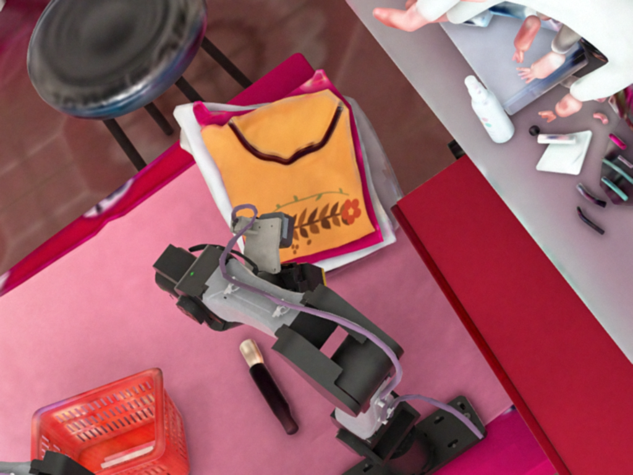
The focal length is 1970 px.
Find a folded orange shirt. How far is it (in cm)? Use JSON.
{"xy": [287, 177], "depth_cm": 270.8}
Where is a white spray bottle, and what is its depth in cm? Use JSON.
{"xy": [495, 121], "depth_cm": 240.1}
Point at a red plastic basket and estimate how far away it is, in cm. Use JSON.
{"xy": [96, 448], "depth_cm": 273.9}
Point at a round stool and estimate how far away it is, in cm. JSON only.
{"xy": [80, 60], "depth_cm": 332.3}
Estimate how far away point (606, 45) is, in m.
2.32
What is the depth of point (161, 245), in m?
2.88
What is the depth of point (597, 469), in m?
2.24
